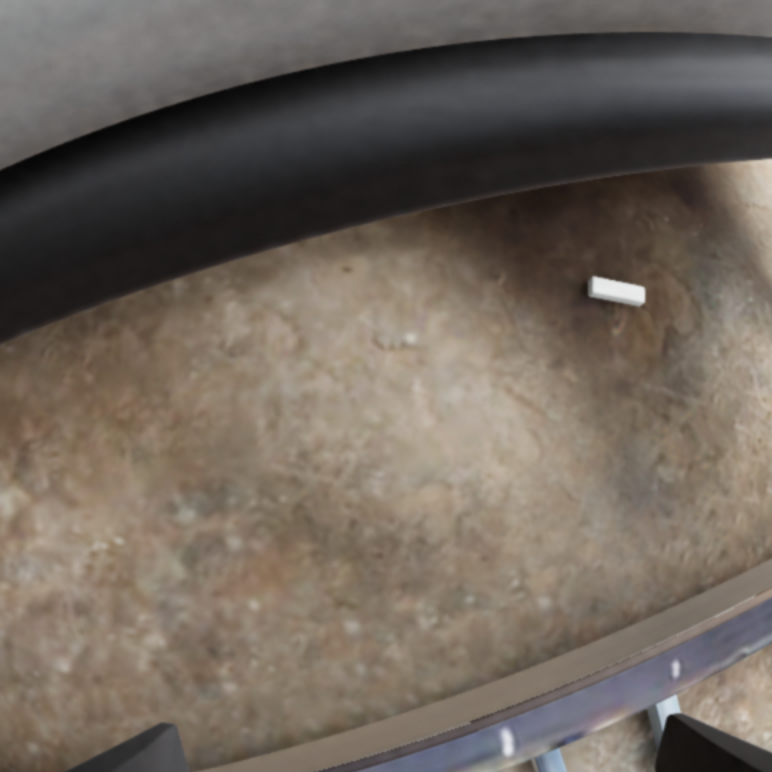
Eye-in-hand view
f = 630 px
Operator: Need the left-right offset of the spot at pixel (588, 6) wrt the fingertips. Answer in a sentence.
Robot: The lateral shift required before the jaws line up with the spot at pixel (588, 6) is 0.039 m right.
Operator: How far ahead of the fingertips, along the approach axis, is the spot at pixel (588, 6)? Answer in a sentence.
Robot: To be level with the spot at pixel (588, 6), the gripper must still advance 0.052 m.
Operator: Relative to the claw's center line in the wrist camera, how far up or down is the spot at pixel (588, 6)? Answer in a sentence.
Robot: The TCP, moving up or down in the tool frame to center on the spot at pixel (588, 6), needs to go 0.149 m up.
